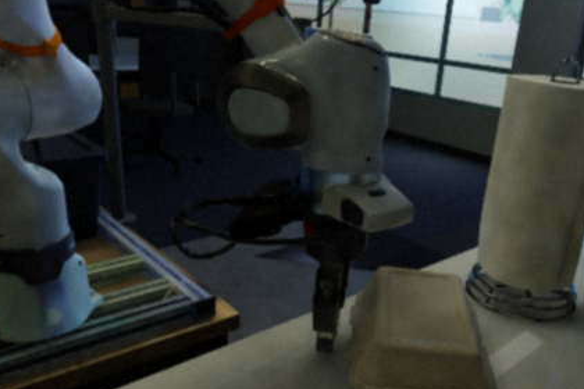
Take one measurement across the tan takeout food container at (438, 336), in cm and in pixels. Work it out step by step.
Real span ~ 15.6 cm
Edge pixels: (351, 332), (484, 347)
Apparent span = sqrt((484 - 351)**2 + (347 - 332)**2) = 134 px
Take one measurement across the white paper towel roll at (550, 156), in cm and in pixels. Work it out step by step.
Real span ~ 28.7 cm
Edge pixels: (526, 290), (565, 78)
Apparent span = sqrt((565 - 526)**2 + (290 - 78)**2) = 216 px
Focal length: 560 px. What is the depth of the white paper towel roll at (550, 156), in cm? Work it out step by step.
Depth = focal length * real span / apparent span = 560 * 28.7 / 216 = 74.4 cm
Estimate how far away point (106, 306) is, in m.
0.929
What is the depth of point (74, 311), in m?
0.844
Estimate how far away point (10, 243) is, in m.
0.760
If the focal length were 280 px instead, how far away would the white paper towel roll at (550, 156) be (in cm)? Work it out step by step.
Depth = focal length * real span / apparent span = 280 * 28.7 / 216 = 37.2 cm
